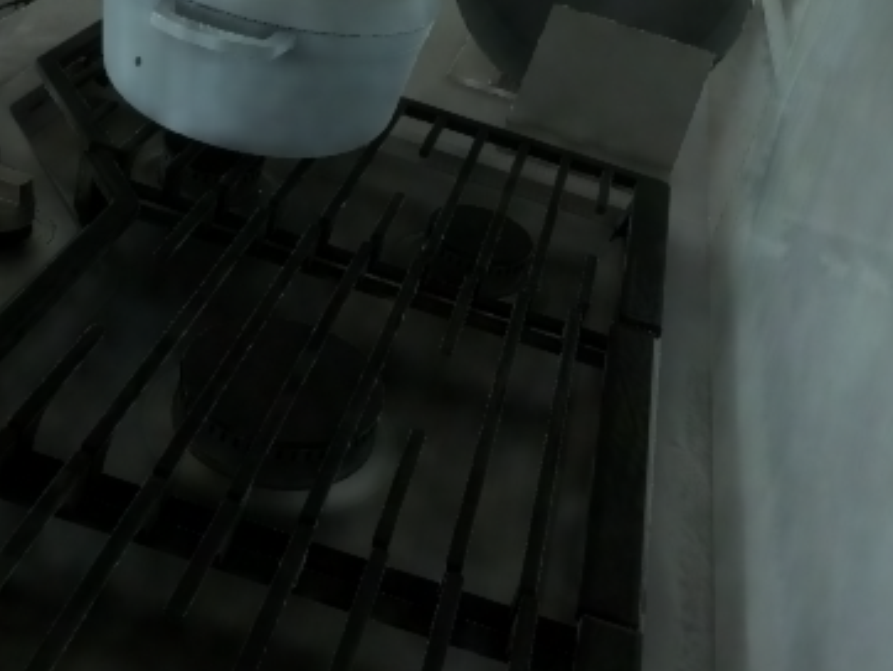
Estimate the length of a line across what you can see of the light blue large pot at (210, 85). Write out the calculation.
True size ≈ 20.6 cm
Opposite edges: (103, 32), (396, 102)
Apparent size = √((396 - 103)² + (102 - 32)²) = 301 px
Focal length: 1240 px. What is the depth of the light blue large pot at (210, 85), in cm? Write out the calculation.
Depth = focal length · true size / apparent size = 1240 · 20.6 / 301 = 84.9 cm
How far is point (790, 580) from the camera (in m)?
0.544
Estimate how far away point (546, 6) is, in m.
1.293
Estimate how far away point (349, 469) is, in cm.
68.5
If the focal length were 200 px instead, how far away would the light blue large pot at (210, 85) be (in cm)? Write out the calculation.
Depth = focal length · true size / apparent size = 200 · 20.6 / 301 = 13.7 cm
